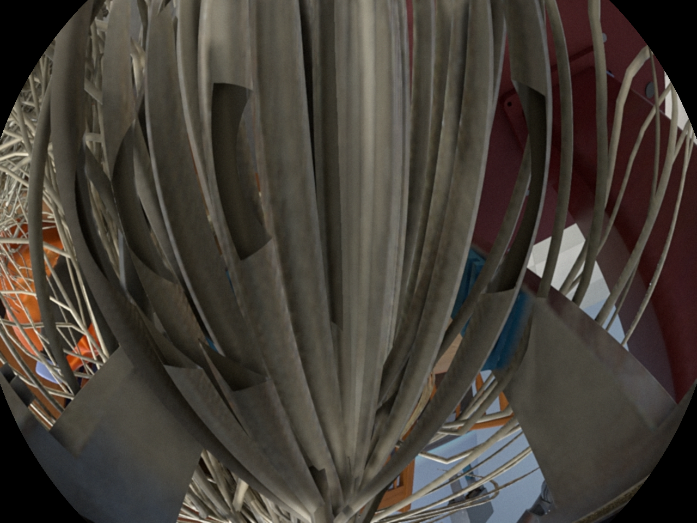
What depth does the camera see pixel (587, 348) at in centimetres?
2.1 centimetres
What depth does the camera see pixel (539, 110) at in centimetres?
1.1 centimetres
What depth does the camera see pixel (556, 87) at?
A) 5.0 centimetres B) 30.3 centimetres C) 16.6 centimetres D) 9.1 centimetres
C
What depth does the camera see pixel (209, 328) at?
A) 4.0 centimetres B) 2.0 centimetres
B
